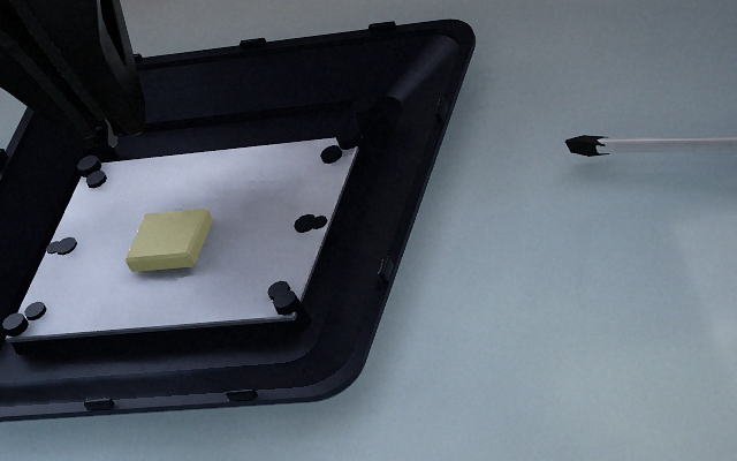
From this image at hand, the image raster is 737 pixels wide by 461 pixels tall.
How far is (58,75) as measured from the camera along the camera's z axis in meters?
0.551

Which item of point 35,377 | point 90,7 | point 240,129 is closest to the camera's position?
point 90,7

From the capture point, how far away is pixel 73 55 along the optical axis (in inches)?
21.26

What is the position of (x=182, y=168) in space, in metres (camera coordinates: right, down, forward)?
(-0.039, -0.013, 0.586)

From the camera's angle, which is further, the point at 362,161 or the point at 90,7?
the point at 362,161

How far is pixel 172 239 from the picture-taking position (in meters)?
0.562

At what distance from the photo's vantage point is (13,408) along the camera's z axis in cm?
54.3

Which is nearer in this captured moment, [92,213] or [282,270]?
[282,270]

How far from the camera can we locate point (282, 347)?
0.540 meters

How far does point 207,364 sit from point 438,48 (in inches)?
3.45

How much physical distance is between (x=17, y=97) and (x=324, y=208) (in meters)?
0.065

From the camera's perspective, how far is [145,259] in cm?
56.1

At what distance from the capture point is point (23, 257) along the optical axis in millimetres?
588

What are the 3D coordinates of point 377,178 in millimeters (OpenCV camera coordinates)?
(2, -11, 568)

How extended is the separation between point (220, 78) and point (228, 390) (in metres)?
0.101

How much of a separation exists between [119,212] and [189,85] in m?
0.040

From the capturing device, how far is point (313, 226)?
21.83 inches
